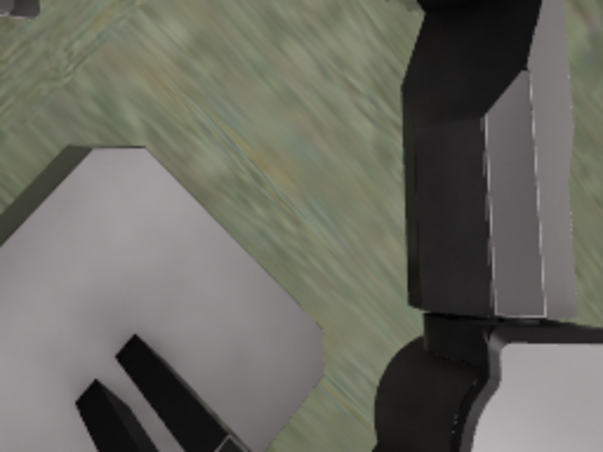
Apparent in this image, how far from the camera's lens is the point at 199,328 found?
3.468ft

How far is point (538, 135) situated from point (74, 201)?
693 mm

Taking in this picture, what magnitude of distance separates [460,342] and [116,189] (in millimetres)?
665

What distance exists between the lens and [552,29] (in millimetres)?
451

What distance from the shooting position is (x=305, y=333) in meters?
1.17

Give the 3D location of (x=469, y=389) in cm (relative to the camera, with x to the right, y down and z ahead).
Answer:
(8.6, 8.8, 39.5)

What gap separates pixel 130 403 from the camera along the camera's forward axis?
1.01 metres

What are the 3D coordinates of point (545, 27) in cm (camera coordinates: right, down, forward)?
(15.1, -13.4, 44.1)

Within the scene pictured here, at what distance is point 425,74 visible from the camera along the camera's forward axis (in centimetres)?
46.2

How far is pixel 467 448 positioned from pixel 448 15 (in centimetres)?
29.7

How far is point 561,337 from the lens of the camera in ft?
1.33

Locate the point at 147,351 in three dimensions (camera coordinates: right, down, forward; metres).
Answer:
(-0.242, 0.188, 0.930)

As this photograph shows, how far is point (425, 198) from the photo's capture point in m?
0.43

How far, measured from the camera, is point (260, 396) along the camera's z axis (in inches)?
44.98

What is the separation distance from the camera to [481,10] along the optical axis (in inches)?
18.41
